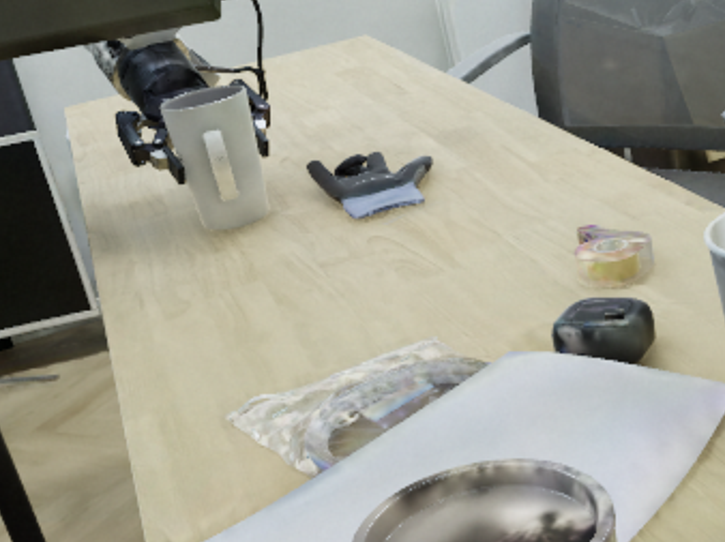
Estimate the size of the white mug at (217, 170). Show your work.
Physical size ~ 14.6 cm
Edges: (201, 90), (229, 228)
Size in pixels = sqrt((229 - 201)**2 + (228 - 90)**2) = 141 px
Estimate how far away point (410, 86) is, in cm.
171.0
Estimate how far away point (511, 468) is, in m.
0.408
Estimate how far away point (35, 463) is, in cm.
243.1
